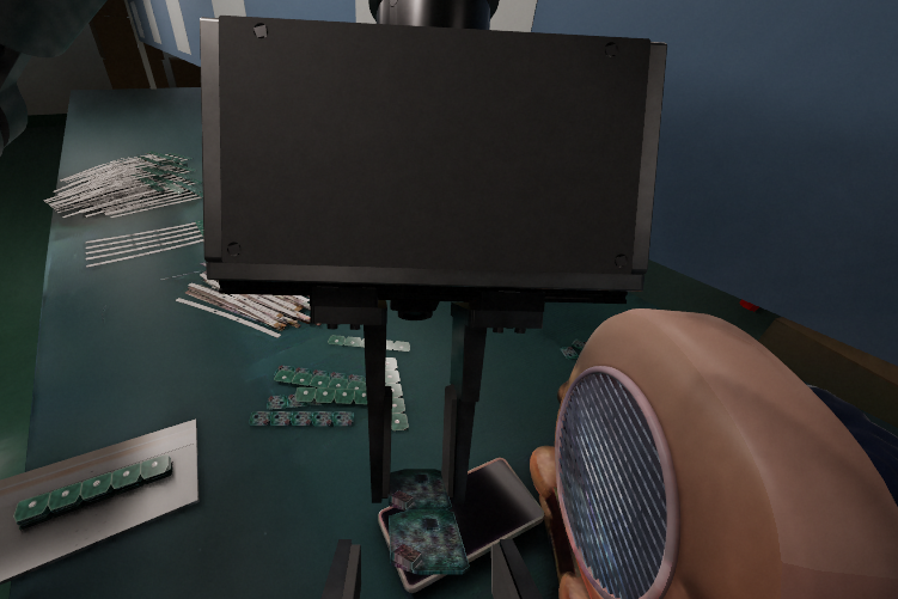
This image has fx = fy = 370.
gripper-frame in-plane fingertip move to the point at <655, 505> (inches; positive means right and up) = [6.6, -2.7]
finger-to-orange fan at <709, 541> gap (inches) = 8.2
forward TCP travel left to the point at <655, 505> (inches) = 5.2
